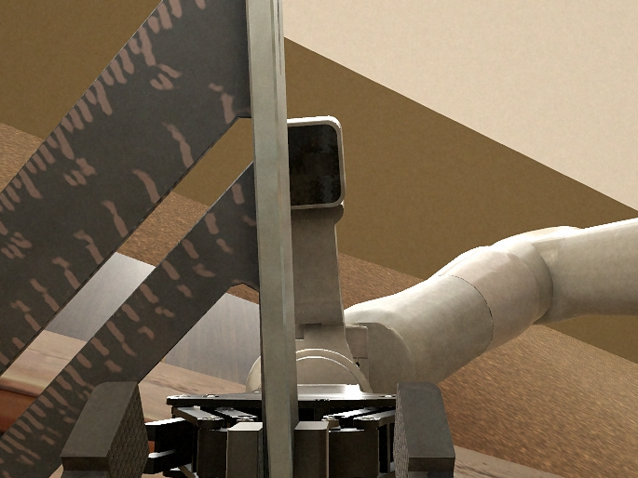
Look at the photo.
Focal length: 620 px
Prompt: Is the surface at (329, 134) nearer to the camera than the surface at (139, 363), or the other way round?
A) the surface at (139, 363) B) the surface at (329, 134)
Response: A)

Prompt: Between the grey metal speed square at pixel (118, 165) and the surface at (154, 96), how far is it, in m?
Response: 0.018 m

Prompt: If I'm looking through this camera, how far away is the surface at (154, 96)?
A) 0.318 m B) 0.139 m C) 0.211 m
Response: B)

